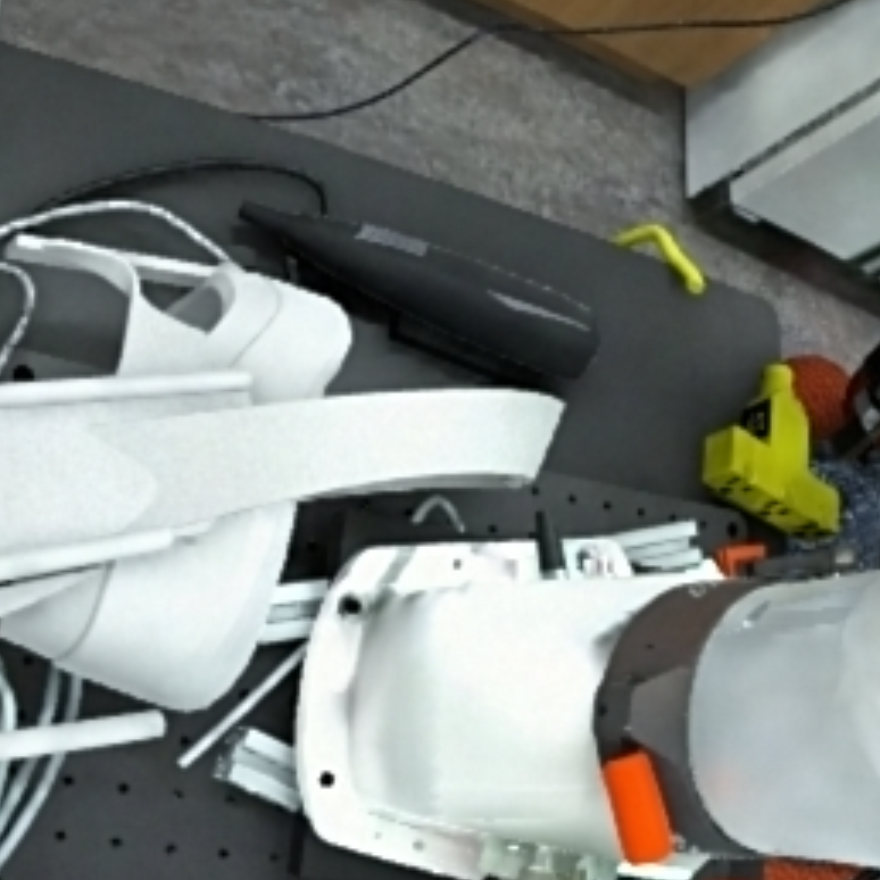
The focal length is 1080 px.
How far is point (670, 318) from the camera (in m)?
0.668
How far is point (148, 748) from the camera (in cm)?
45.6
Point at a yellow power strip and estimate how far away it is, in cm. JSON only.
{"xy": [755, 479], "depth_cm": 60.1}
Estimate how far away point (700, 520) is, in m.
0.615
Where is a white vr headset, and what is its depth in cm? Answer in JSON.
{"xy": [86, 496], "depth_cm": 37.9}
